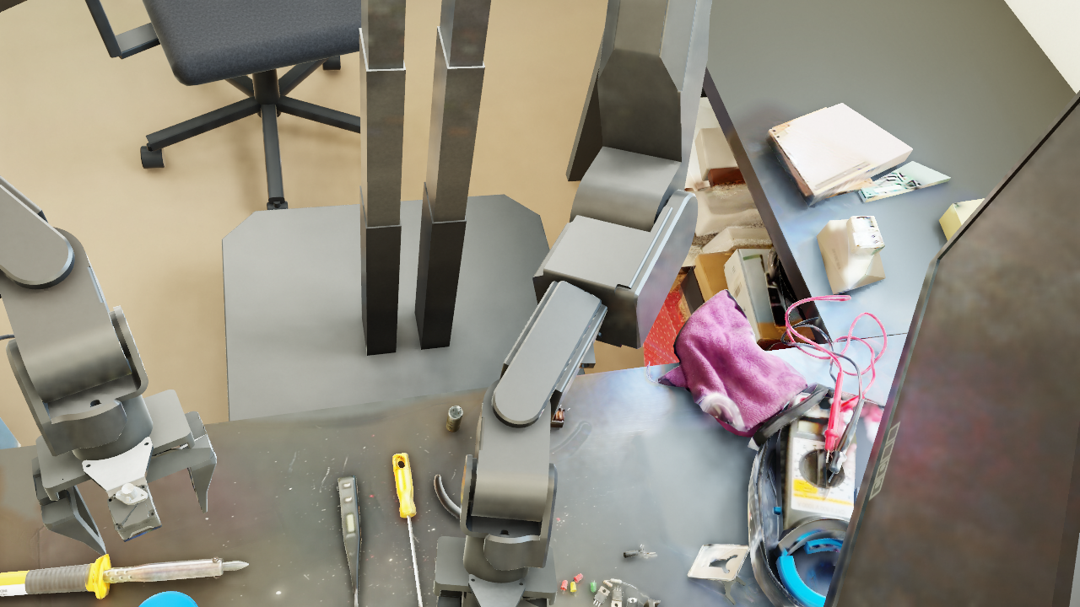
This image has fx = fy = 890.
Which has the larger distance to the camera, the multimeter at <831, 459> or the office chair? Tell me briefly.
The farther one is the office chair.
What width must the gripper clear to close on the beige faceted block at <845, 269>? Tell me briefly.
Roughly 0.081 m.
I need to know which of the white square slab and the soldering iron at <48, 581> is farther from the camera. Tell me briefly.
The white square slab is the more distant one.
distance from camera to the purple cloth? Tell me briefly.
Somewhere near 0.939 m.
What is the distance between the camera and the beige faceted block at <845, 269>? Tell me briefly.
The camera is 1.086 m from the beige faceted block at <845, 269>.
